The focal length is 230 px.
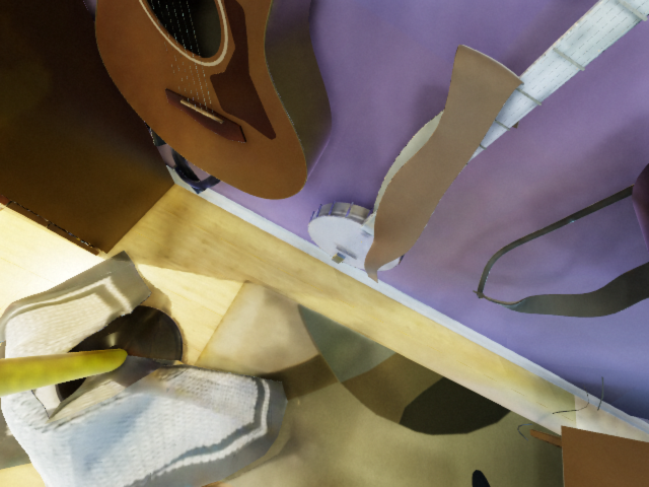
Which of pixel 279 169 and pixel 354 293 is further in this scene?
pixel 354 293

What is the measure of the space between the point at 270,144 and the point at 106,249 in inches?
34.90

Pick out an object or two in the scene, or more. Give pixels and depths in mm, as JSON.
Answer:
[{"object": "banjo", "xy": [506, 94], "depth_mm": 241}, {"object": "acoustic guitar", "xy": [242, 73], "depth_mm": 309}]

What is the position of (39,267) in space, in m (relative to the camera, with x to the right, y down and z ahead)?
(-0.997, 0.083, 0.817)

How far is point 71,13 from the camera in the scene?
471 mm

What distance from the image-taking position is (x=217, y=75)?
0.33 meters

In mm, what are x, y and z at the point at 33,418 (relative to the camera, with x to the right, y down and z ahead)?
(-628, 378, 505)

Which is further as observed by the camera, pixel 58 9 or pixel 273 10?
pixel 58 9

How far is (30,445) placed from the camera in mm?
505

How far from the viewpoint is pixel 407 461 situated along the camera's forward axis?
0.92 meters

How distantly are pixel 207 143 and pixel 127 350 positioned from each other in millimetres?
743

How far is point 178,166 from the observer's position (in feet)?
2.27

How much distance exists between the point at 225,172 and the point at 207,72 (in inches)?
8.55

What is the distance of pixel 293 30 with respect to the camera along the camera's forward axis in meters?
0.32

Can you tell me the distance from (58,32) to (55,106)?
143mm

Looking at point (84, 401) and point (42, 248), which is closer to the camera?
point (84, 401)

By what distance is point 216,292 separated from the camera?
944 millimetres

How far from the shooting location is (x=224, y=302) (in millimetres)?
939
